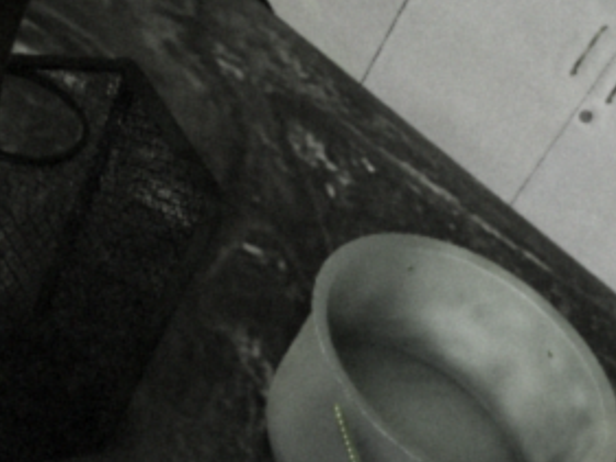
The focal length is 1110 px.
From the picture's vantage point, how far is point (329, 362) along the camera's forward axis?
0.343 meters

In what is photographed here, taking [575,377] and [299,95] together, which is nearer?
[575,377]

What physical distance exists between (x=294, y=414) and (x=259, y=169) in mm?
166

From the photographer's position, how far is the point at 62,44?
512mm

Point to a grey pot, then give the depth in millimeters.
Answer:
(443, 364), 449 millimeters

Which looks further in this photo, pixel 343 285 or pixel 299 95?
pixel 299 95

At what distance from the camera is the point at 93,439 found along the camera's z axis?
1.117 ft

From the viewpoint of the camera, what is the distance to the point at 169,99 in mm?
517

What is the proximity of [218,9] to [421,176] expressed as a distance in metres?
0.142

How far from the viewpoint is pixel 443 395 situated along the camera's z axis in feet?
1.443

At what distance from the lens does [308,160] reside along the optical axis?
529 millimetres

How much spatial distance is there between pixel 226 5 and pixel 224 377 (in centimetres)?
27.2

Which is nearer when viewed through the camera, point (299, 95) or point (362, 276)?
point (362, 276)

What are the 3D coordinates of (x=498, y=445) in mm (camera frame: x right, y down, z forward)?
(75, 85, 431)

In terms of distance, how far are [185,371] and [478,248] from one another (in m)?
0.196

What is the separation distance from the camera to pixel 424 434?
1.370ft

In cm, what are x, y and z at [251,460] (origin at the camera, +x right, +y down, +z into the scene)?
(-1.9, 7.8, 37.5)

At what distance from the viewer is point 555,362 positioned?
1.366 feet
